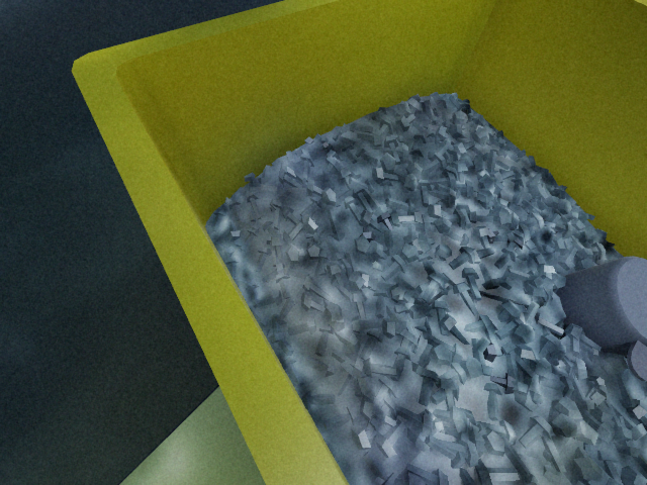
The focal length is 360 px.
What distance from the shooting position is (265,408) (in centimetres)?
3.9

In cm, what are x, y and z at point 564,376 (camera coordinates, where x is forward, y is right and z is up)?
(7.8, 5.3, -2.9)

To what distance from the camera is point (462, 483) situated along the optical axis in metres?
0.066

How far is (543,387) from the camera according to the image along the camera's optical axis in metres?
0.077

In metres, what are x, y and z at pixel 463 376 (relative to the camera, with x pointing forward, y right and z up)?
(0.075, 0.029, -0.028)

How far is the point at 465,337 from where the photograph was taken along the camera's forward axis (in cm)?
8.1

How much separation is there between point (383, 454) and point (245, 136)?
3.28 inches

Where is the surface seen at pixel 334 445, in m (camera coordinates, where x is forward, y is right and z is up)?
(0.071, 0.002, -0.041)

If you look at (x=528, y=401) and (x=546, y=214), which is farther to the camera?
(x=546, y=214)

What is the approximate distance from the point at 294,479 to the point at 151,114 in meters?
0.078

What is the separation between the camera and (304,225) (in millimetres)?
97

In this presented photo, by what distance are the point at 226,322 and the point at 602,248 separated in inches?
4.28

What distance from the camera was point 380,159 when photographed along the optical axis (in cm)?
10.3

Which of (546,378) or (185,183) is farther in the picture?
(185,183)

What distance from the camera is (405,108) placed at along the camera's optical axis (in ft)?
0.370

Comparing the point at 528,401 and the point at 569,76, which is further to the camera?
the point at 569,76

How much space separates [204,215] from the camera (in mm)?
111

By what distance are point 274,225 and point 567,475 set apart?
0.280 feet

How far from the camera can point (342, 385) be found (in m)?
0.076

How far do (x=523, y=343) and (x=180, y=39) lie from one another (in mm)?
101

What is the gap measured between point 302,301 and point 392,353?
0.024 m
